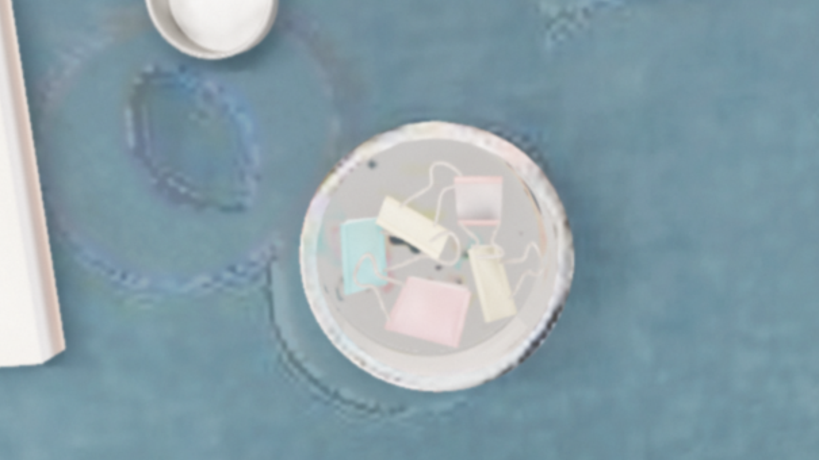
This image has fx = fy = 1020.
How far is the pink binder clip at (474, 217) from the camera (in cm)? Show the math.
Physical size ≈ 1.8 cm
Edges: (457, 218), (500, 216)
Size in the image = √((500 - 457)² + (218 - 216)²) = 43 px
Distance = focal length · physical size / size in the image = 1020 · 1.8 / 43 = 42.7 cm
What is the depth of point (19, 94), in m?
0.43
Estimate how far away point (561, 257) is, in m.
0.39
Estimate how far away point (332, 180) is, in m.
0.38
